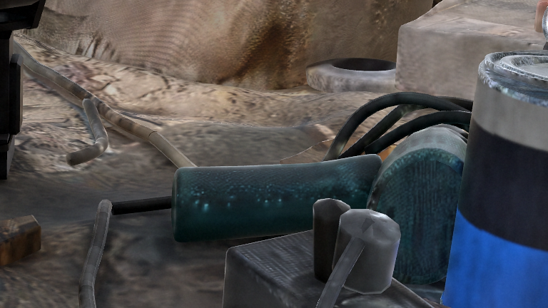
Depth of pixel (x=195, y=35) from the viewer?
105.7 centimetres
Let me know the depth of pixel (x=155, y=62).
107.0 centimetres
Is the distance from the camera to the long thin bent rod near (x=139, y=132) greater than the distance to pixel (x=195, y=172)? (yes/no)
yes
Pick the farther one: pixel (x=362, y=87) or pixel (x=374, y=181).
pixel (x=362, y=87)
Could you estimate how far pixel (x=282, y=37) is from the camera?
105.8 centimetres
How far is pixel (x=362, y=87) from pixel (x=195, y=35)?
12.9 centimetres
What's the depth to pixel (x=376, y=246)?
53.3 centimetres
